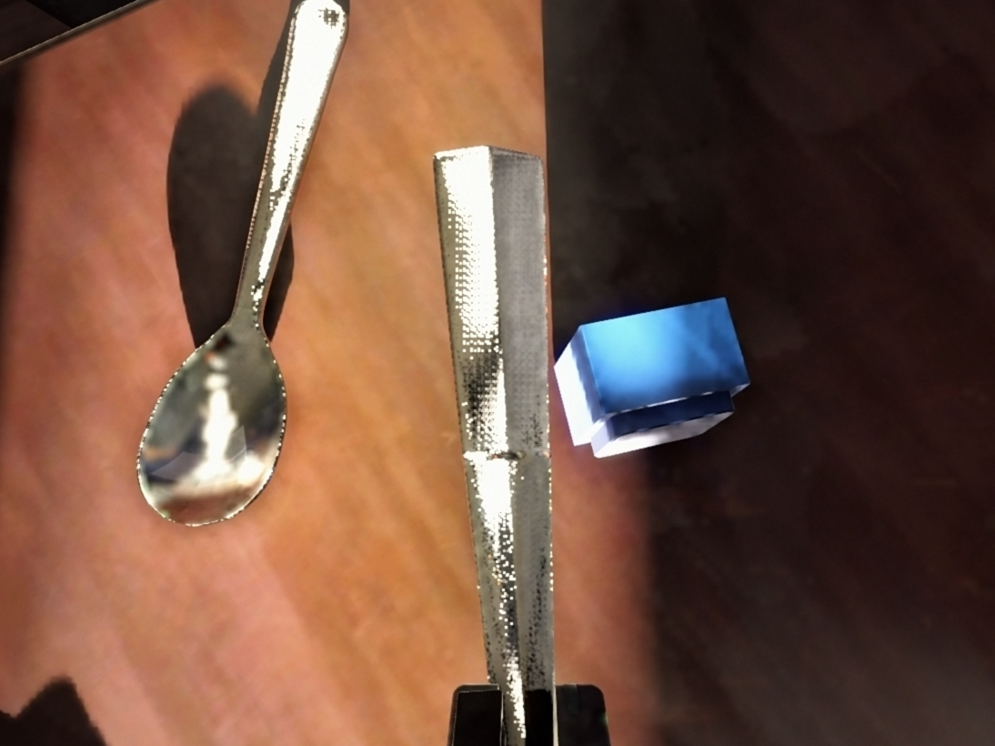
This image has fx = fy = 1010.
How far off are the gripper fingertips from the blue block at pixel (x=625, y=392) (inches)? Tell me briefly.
The gap is 3.1 inches.
